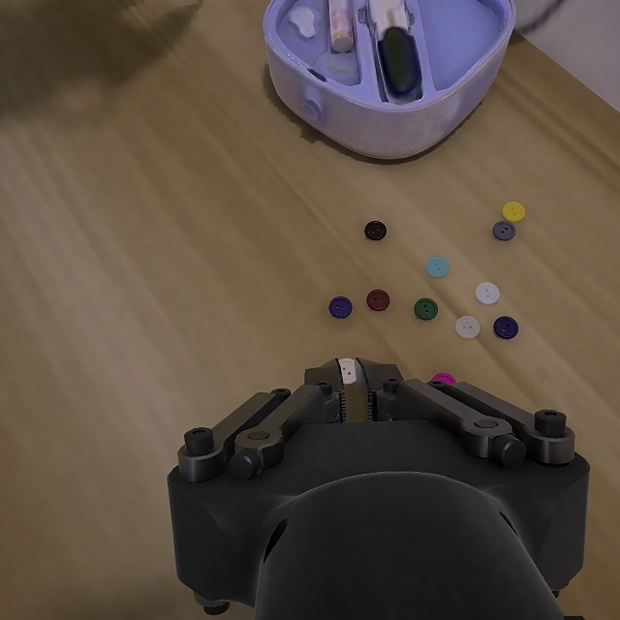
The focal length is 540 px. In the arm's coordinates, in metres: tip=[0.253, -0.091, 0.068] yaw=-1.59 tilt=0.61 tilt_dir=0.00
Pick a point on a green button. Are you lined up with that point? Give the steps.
Green button: pixel (418, 309)
Spot straight below the gripper: (345, 374)
Gap right in the image: about 0.037 m
Gap up in the image: about 0.030 m
Image right, in the arm's axes = (cos(yaw), sin(yaw)) = (cos(-1.59), sin(-1.59)) = (-0.019, -1.000)
Image up, in the arm's axes = (-sin(yaw), cos(yaw)) = (1.000, -0.019)
Move = gap right * image right + gap up * image up = 0.037 * (-0.019, -1.000) + 0.030 * (1.000, -0.019) = (0.029, -0.038) m
Goal = tip + move = (0.253, -0.091) + (0.029, -0.038) = (0.282, -0.129) m
Distance to move = sqrt(0.029^2 + (-0.038)^2) = 0.048 m
Lined up (within 0.02 m)? 0.048 >= 0.02, so no
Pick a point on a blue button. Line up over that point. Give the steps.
Blue button: pixel (443, 263)
Spot straight below the gripper: (345, 374)
Gap right in the image: about 0.052 m
Gap up in the image: about 0.054 m
Image right, in the arm's axes = (cos(yaw), sin(yaw)) = (cos(-1.59), sin(-1.59)) = (-0.019, -1.000)
Image up, in the arm's axes = (-sin(yaw), cos(yaw)) = (1.000, -0.019)
Move = gap right * image right + gap up * image up = 0.052 * (-0.019, -1.000) + 0.054 * (1.000, -0.019) = (0.053, -0.053) m
Goal = tip + move = (0.253, -0.091) + (0.053, -0.053) = (0.306, -0.144) m
Distance to move = sqrt(0.053^2 + (-0.053)^2) = 0.075 m
Lined up before the move (within 0.02 m)? 0.075 >= 0.02, so no
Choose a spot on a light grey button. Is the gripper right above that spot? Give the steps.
Light grey button: pixel (459, 323)
Spot straight below the gripper: (345, 374)
Gap right in the image: about 0.055 m
Gap up in the image: about 0.021 m
Image right, in the arm's axes = (cos(yaw), sin(yaw)) = (cos(-1.59), sin(-1.59)) = (-0.019, -1.000)
Image up, in the arm's axes = (-sin(yaw), cos(yaw)) = (1.000, -0.019)
Move = gap right * image right + gap up * image up = 0.055 * (-0.019, -1.000) + 0.021 * (1.000, -0.019) = (0.020, -0.055) m
Goal = tip + move = (0.253, -0.091) + (0.020, -0.055) = (0.273, -0.146) m
Distance to move = sqrt(0.020^2 + (-0.055)^2) = 0.059 m
Lined up (within 0.02 m)? 0.059 >= 0.02, so no
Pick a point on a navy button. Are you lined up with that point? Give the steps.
Navy button: pixel (510, 329)
Spot straight below the gripper: (345, 374)
Gap right in the image: about 0.078 m
Gap up in the image: about 0.016 m
Image right, in the arm's axes = (cos(yaw), sin(yaw)) = (cos(-1.59), sin(-1.59)) = (-0.019, -1.000)
Image up, in the arm's axes = (-sin(yaw), cos(yaw)) = (1.000, -0.019)
Move = gap right * image right + gap up * image up = 0.078 * (-0.019, -1.000) + 0.016 * (1.000, -0.019) = (0.015, -0.078) m
Goal = tip + move = (0.253, -0.091) + (0.015, -0.078) = (0.268, -0.169) m
Distance to move = sqrt(0.015^2 + (-0.078)^2) = 0.079 m
Lined up (within 0.02 m)? 0.079 >= 0.02, so no
